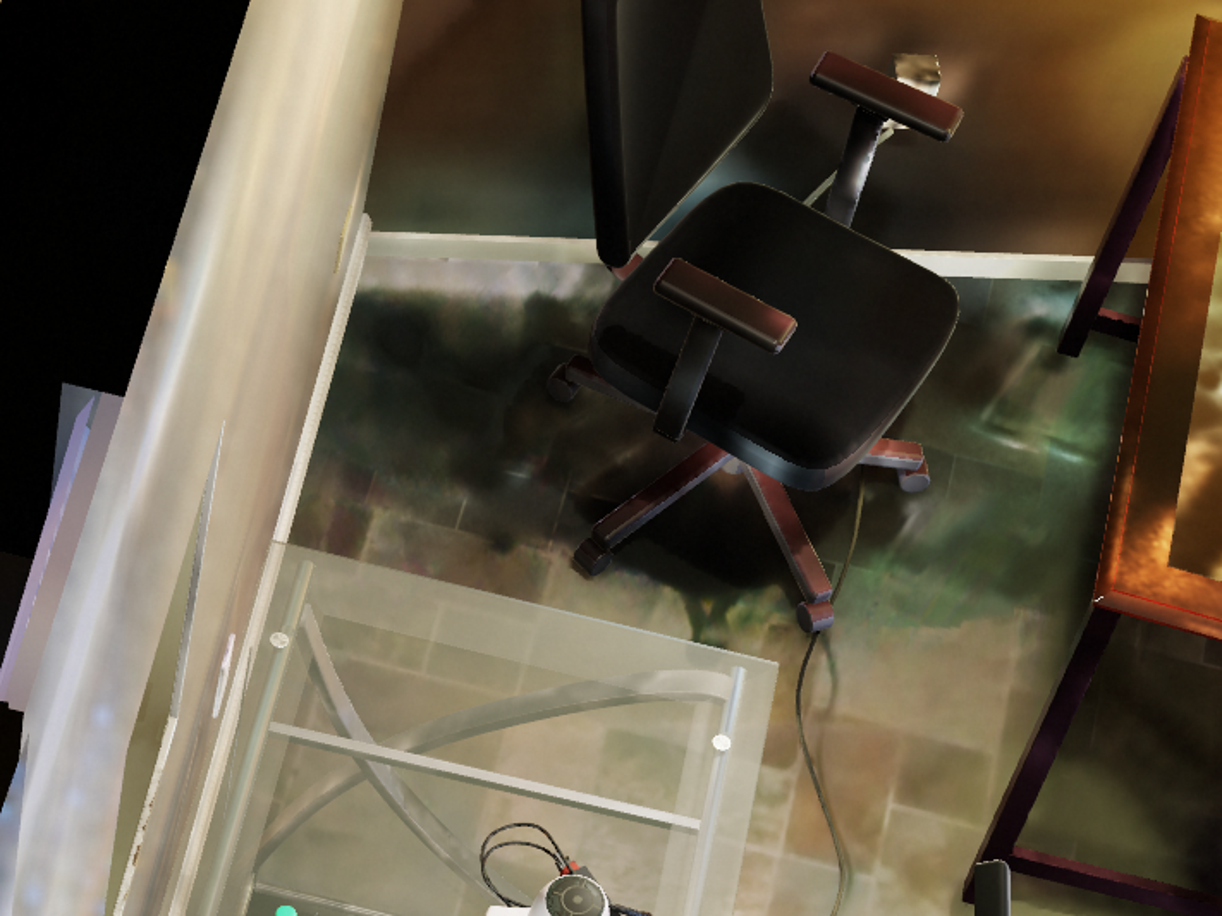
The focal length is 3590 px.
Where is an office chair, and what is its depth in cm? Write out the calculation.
Pixel: (858, 322)
Edge pixels: (606, 300), (953, 331)
Apparent span = √((953 - 606)² + (331 - 300)²) = 348 px
True span ≈ 56.2 cm
Depth = focal length · true span / apparent span = 3590 · 56.2 / 348 = 579.8 cm
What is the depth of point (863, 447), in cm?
558.6
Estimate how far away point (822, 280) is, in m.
5.748
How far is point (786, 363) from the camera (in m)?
5.638
